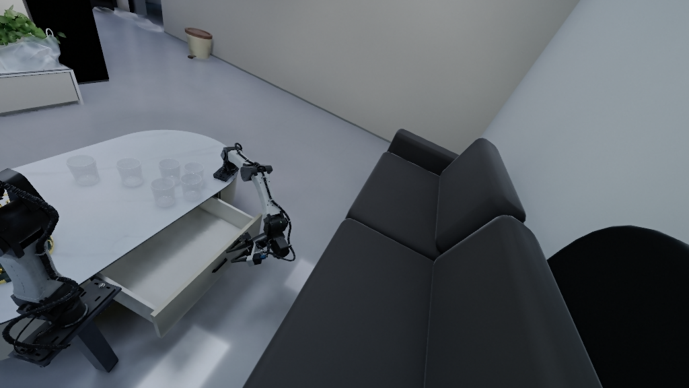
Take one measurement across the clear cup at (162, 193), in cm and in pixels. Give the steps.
True span ≈ 11.8 cm
Endpoints: (162, 177), (162, 206)
Apparent span = 206 − 177 = 29 px
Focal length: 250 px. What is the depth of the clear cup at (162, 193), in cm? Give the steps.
Distance = focal length × true span / apparent span = 250 × 11.8 / 29 = 101.7 cm
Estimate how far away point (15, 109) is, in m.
1.599
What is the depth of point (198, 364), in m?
0.972
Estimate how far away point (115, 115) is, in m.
1.935
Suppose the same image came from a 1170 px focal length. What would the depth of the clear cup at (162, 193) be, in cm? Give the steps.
Distance = focal length × true span / apparent span = 1170 × 11.8 / 29 = 476.1 cm
